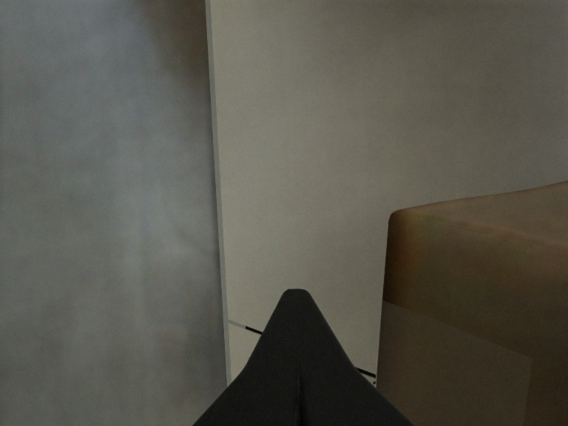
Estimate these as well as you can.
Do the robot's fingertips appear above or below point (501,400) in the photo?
above

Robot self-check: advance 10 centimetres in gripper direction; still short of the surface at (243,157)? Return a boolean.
true

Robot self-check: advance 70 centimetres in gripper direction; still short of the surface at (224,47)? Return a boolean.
false

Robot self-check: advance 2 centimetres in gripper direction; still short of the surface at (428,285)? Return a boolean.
false

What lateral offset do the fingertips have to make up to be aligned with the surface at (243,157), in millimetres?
left by 29 millimetres

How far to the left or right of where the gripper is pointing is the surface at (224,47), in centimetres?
left by 4.3 centimetres

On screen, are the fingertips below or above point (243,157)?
below

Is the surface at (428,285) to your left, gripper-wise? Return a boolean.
false

